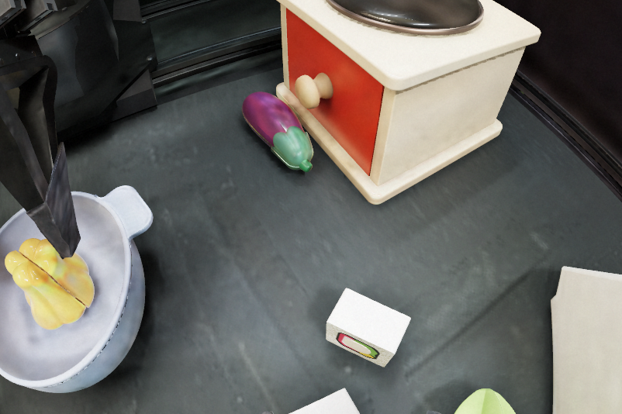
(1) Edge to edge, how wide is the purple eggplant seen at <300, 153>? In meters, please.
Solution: 0.030
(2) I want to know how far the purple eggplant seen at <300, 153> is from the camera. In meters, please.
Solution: 0.262
